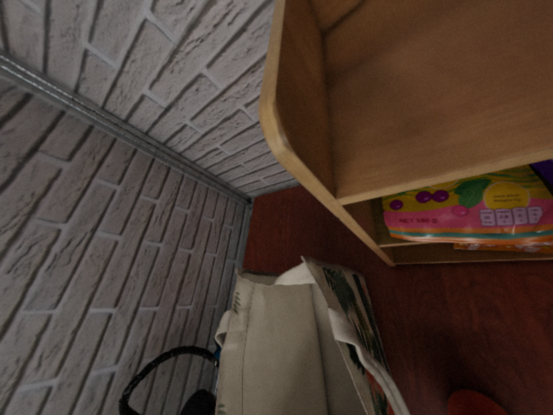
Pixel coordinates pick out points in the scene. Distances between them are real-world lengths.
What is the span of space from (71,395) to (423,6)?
0.761 metres

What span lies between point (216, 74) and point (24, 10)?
0.927 feet

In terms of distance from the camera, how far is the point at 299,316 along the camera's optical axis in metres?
0.368

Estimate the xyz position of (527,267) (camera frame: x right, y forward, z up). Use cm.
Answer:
(36.9, 26.7, -8.8)

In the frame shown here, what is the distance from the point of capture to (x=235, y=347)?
0.251 meters

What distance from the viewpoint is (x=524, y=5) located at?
109 mm

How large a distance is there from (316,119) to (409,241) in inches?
7.50

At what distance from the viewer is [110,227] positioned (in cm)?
42.7

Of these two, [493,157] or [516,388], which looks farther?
[516,388]

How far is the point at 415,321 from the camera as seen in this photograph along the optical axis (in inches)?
12.47

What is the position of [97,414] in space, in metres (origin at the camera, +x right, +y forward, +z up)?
(-0.361, 0.366, -0.417)

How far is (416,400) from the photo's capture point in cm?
28.2

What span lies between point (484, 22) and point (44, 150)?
0.655 metres

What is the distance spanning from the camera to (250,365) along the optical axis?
26.1cm

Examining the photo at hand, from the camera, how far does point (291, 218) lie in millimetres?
574

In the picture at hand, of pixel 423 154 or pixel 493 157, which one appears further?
pixel 423 154

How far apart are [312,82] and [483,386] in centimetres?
44.6

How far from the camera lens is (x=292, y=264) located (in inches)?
20.03

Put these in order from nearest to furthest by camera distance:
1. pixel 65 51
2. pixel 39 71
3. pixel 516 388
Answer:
pixel 516 388
pixel 65 51
pixel 39 71

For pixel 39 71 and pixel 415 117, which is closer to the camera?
pixel 415 117

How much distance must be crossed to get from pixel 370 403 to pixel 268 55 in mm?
282

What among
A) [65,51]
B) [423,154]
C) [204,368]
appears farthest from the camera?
[204,368]

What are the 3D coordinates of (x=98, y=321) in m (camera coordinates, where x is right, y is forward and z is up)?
(-0.378, 0.387, -0.242)
